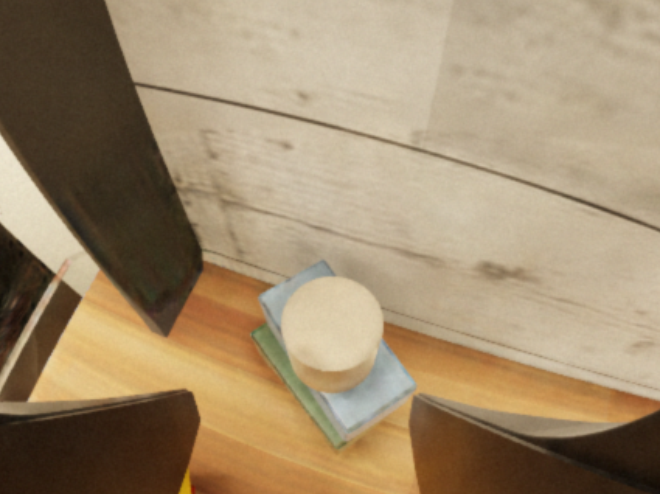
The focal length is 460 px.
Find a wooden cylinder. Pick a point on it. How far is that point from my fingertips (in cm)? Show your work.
Where the fingertips would meet: pixel (301, 408), depth ≈ 10.8 cm
Wooden cylinder: pixel (340, 354), depth ≈ 12.3 cm
Ahead = object depth − fingertip depth = 12.3 − 10.8 = 1.5 cm
Right of the fingertips ≈ 1.0 cm
Down from the fingertips ≈ -1.0 cm
Total distance = √(ahead² + right² + down²) = √(1.5² + 1.0² + (-1.0)²) = 2.1 cm
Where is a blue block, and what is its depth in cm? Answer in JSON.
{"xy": [350, 421], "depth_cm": 14.1}
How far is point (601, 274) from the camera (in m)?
0.132
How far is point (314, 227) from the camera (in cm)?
17.0
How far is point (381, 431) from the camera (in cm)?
19.4
